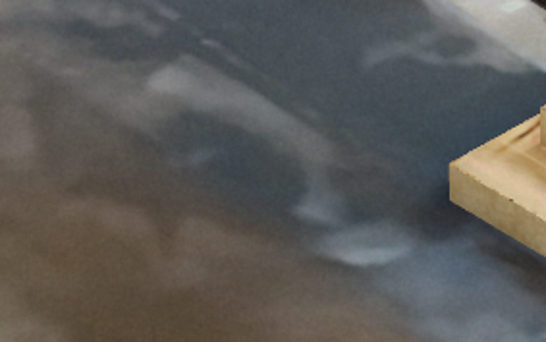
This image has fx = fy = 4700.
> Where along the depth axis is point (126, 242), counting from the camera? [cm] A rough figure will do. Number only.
174
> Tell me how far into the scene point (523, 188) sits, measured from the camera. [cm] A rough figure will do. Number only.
173
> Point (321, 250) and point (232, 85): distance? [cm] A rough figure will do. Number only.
12
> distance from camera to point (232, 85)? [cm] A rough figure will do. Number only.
182
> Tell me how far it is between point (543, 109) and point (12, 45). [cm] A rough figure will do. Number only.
23
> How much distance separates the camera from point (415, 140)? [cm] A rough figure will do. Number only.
179
